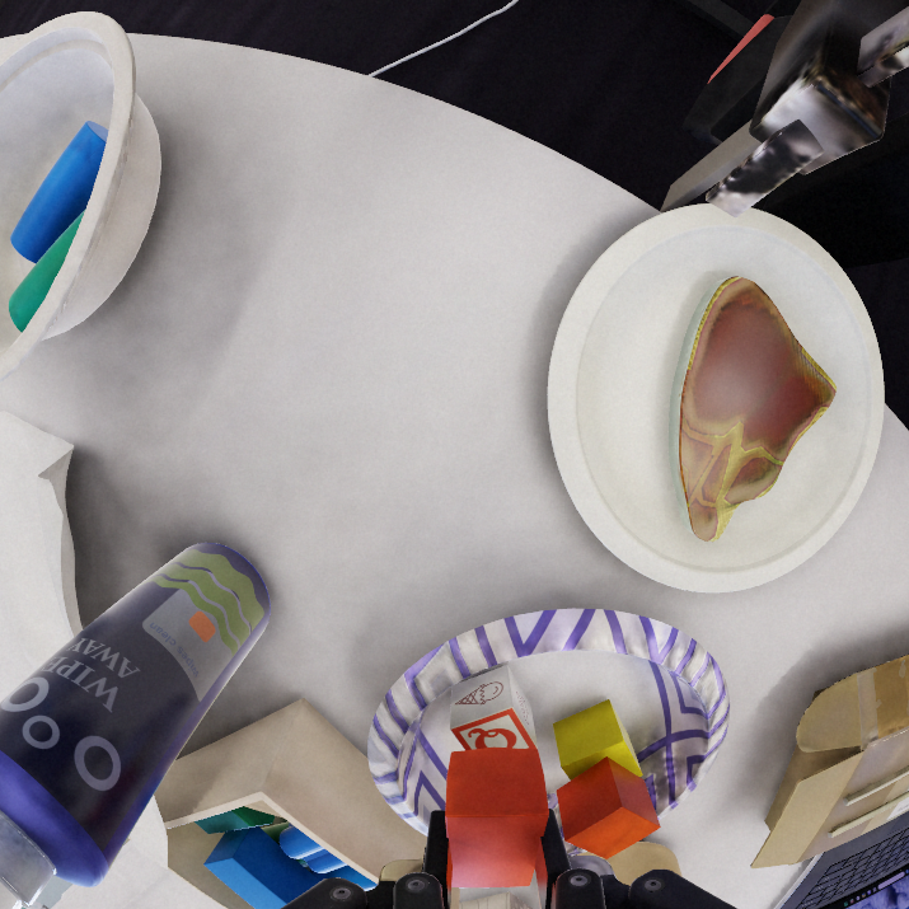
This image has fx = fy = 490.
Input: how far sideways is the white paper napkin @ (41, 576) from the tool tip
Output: left: 24.8 cm
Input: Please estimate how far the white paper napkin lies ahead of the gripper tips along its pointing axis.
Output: 5.1 cm
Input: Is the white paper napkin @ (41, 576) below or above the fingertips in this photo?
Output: above
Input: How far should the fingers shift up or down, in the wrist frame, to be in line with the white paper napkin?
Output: up: 7.0 cm
